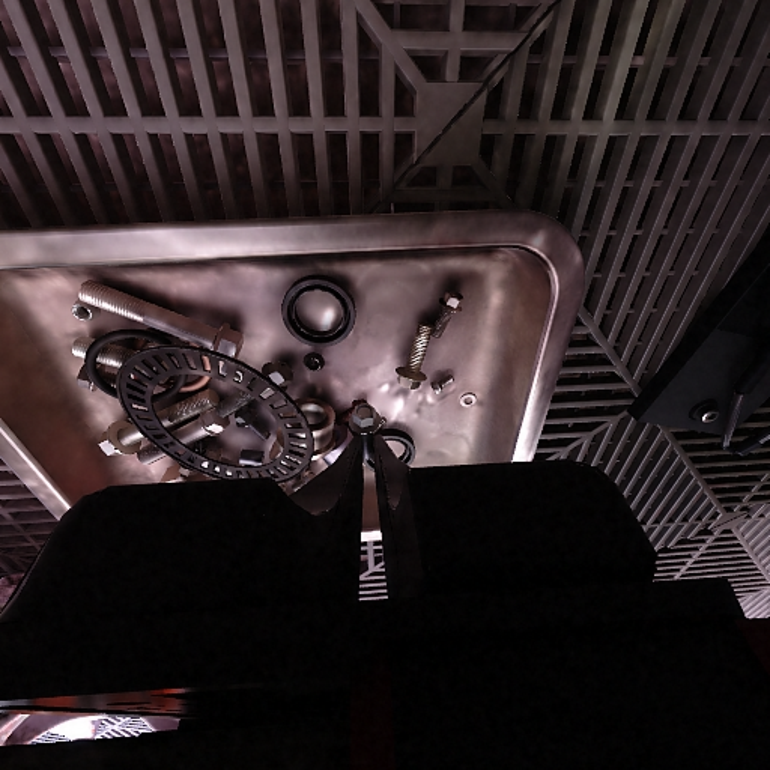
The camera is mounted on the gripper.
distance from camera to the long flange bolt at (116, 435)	18 centimeters
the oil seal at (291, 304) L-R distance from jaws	3 centimeters to the left
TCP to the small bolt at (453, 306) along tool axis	5 centimeters
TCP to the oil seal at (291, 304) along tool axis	6 centimeters
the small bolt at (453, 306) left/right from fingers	4 centimeters to the right
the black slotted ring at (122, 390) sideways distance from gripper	11 centimeters to the left
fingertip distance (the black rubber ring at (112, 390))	13 centimeters
